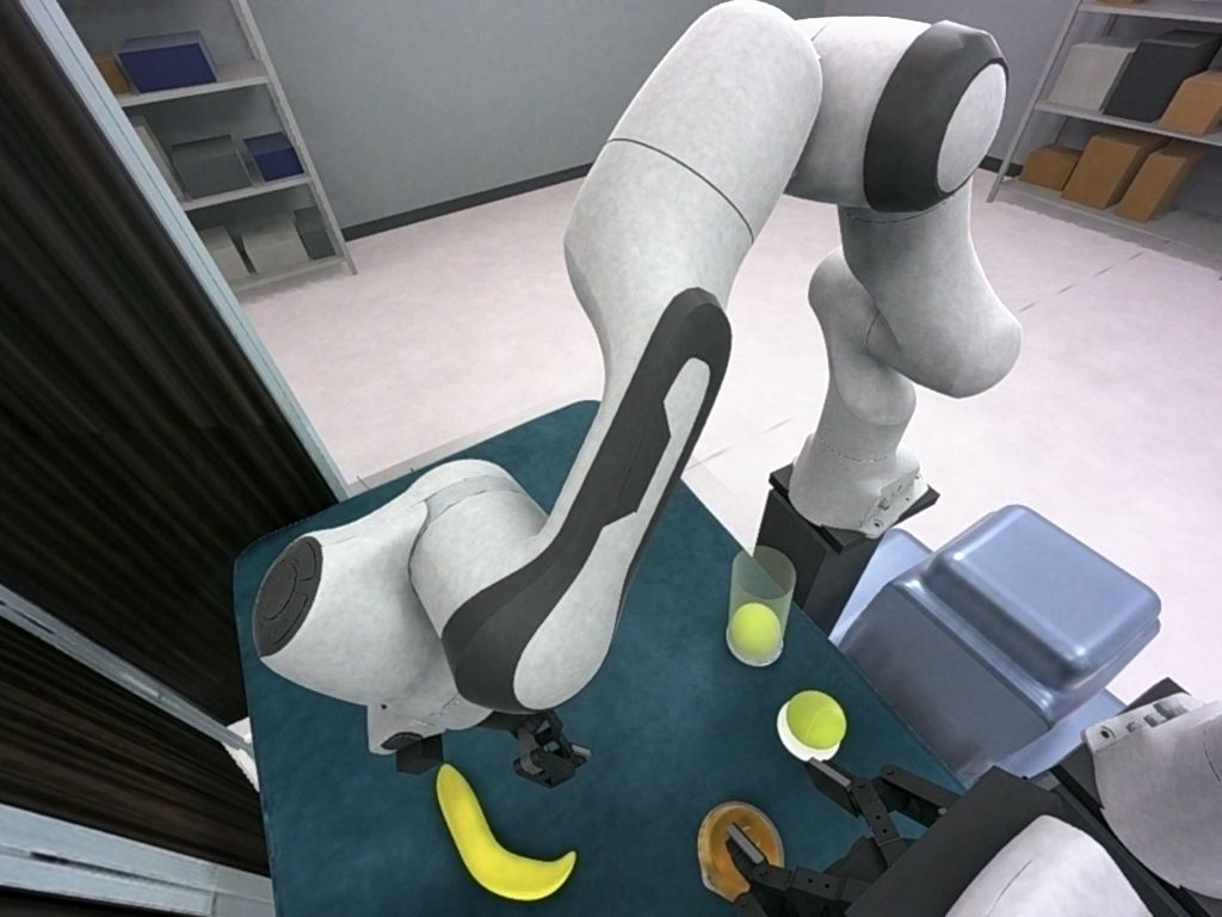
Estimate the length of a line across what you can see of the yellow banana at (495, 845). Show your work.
Real span ≈ 14.8 cm
Opposite edges: (441, 808), (557, 888)
Apparent span = sqrt((557 - 441)^2 + (888 - 808)^2) = 141 px
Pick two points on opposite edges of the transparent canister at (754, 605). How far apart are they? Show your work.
Real span ≈ 6.8 cm
Opposite edges: (730, 603), (789, 608)
Apparent span = sqrt((789 - 730)^2 + (608 - 603)^2) = 59 px
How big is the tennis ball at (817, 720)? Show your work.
Real span ≈ 6.3 cm
Opposite edges: (786, 720), (844, 720)
Apparent span = 844 - 786 = 58 px
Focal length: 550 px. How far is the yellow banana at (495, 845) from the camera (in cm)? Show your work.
Distance from the camera = focal length * real span / apparent span = 550 * 14.8 / 141 = 57.7 cm
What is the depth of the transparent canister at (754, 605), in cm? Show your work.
Distance from the camera = focal length * real span / apparent span = 550 * 6.8 / 59 = 63.4 cm
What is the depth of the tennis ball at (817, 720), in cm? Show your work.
Distance from the camera = focal length * real span / apparent span = 550 * 6.3 / 58 = 59.7 cm
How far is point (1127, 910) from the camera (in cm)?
17.6
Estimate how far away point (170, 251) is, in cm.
65.8
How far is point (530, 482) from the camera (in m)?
0.959
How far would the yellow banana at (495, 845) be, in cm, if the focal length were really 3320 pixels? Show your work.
Distance from the camera = focal length * real span / apparent span = 3320 * 14.8 / 141 = 348.5 cm
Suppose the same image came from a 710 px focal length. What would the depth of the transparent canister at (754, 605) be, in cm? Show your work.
Distance from the camera = focal length * real span / apparent span = 710 * 6.8 / 59 = 81.8 cm
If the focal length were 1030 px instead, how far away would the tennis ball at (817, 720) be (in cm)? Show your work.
Distance from the camera = focal length * real span / apparent span = 1030 * 6.3 / 58 = 111.9 cm
